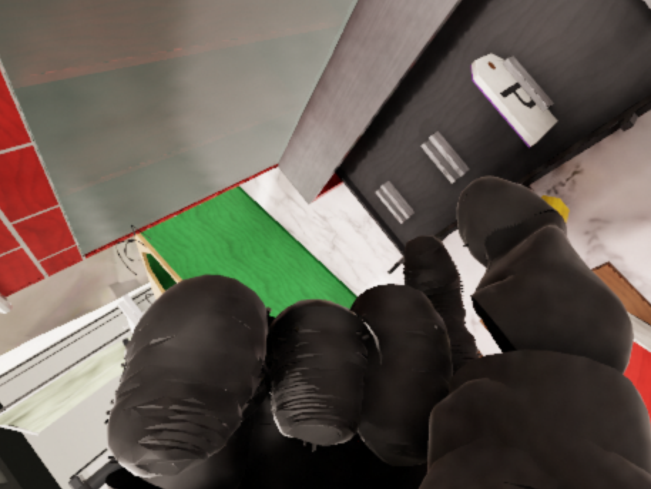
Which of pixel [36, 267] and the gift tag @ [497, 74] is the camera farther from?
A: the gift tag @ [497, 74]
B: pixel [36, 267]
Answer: B
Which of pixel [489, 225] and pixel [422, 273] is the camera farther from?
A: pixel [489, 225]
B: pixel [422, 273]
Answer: B
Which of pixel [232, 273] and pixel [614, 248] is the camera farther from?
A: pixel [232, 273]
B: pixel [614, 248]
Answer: A
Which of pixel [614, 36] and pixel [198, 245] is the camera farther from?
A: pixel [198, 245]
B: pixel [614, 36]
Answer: A
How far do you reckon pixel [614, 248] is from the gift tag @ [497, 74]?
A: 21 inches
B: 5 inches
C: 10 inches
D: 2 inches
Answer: B
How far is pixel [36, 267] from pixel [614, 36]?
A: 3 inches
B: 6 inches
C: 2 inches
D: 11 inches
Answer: D
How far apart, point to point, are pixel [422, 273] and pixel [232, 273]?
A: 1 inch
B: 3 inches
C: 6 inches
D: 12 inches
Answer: D
